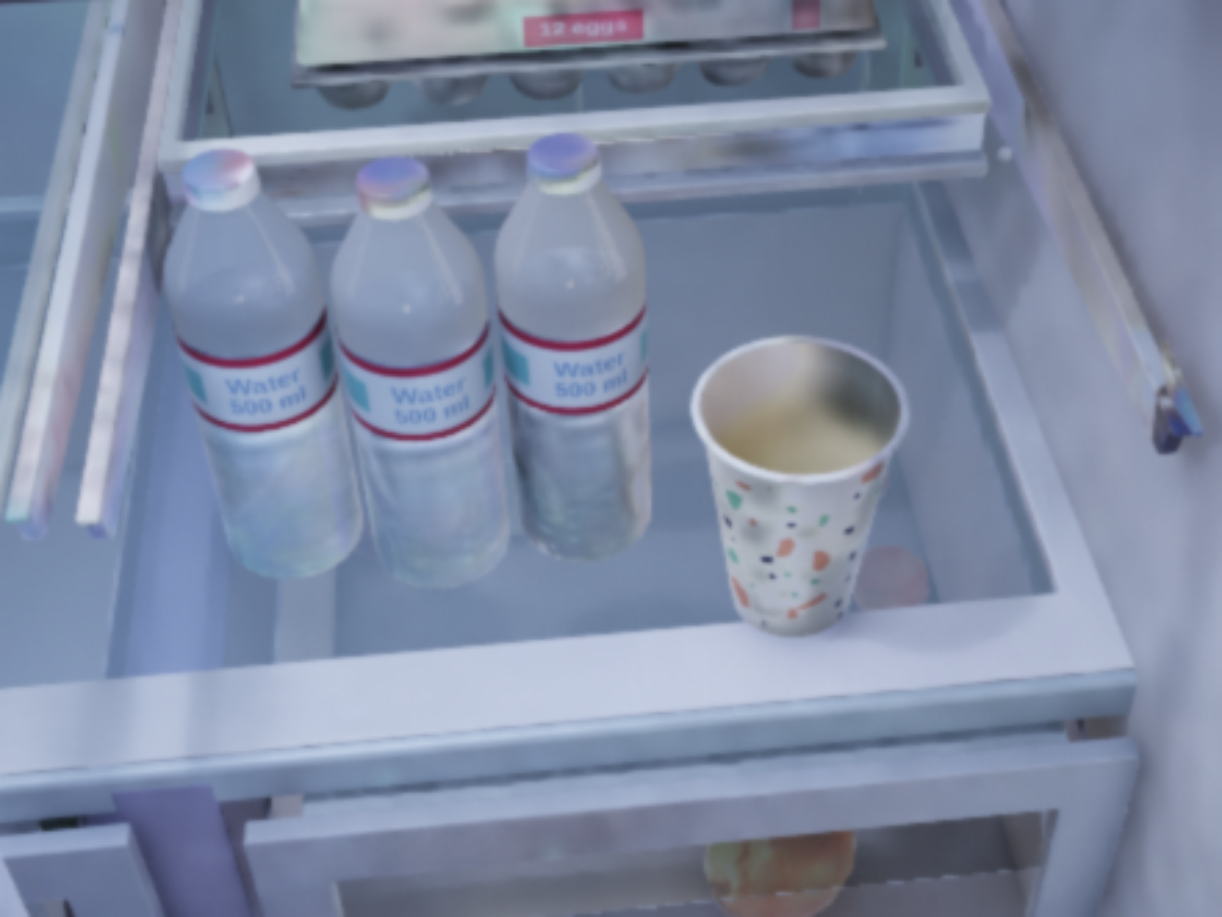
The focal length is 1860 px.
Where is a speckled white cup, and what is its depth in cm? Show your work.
Location: (804, 464)
Edge pixels: (784, 335), (845, 611)
Span in the image = √((845 − 784)² + (611 − 335)²) = 283 px
Physical span ≈ 12.5 cm
Distance from the camera = focal length × physical span / span in the image = 1860 × 12.5 / 283 = 82.2 cm
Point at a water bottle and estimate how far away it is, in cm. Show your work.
Location: (267, 464)
Edge pixels: (191, 401), (337, 371)
Span in the image = √((337 − 191)² + (401 − 371)²) = 149 px
Physical span ≈ 6.2 cm
Distance from the camera = focal length × physical span / span in the image = 1860 × 6.2 / 149 = 77.4 cm
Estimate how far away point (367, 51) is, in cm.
77.8
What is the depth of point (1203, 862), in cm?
74.5
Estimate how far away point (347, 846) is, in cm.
78.4
